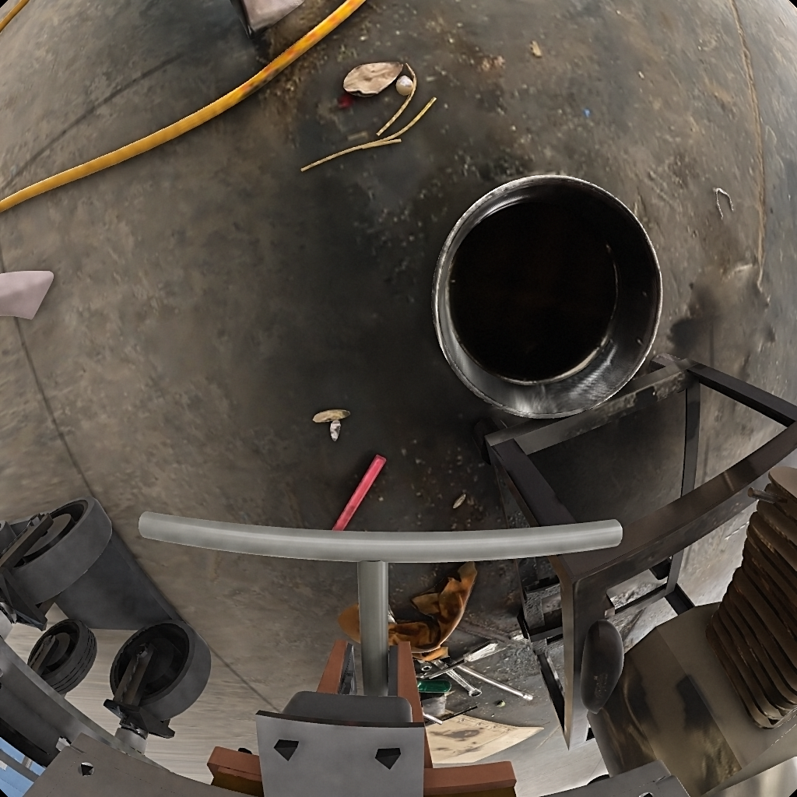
Question: Estimate the gripper-frame move that brings the fingertips to the black metal engine stand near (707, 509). Reply in plain English.
Answer: Go 8.0 inches right, 1.1 inches up and 2.4 inches forward.

Question: How far does the hand have to reach forward to get level with the orange rag near (430, 602)? Reply in plain English.
Answer: About 14.5 inches, forward only.

Question: How far must I translate sideways so my jaws align with the orange rag near (430, 602)? Reply in plain English.
Answer: 2.2 inches right or so.

